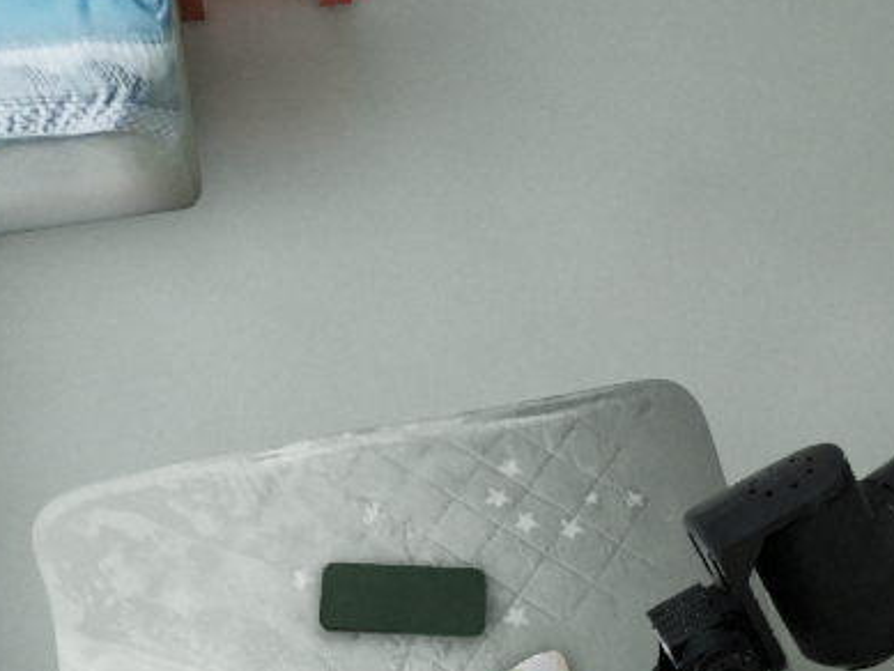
**Question:** Is the dark green phone at [421, 607] more than 4 centimeters wide, edge to edge? Answer yes or no.
**Answer:** Yes.

**Question:** What is the real-world size of the dark green phone at [421, 607] at its longest?
**Answer:** 16 centimeters.

